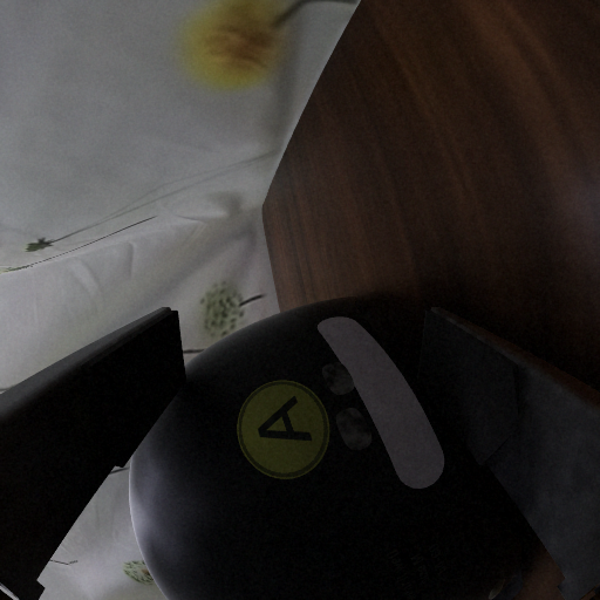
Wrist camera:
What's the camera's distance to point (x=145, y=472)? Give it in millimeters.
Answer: 81 millimeters.
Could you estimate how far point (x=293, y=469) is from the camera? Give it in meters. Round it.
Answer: 0.07 meters.
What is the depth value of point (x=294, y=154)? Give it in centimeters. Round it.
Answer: 23 centimeters.
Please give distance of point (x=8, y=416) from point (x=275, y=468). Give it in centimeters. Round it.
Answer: 6 centimeters.
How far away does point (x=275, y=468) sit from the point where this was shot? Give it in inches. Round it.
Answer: 3 inches.
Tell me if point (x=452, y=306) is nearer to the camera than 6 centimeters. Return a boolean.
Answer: False
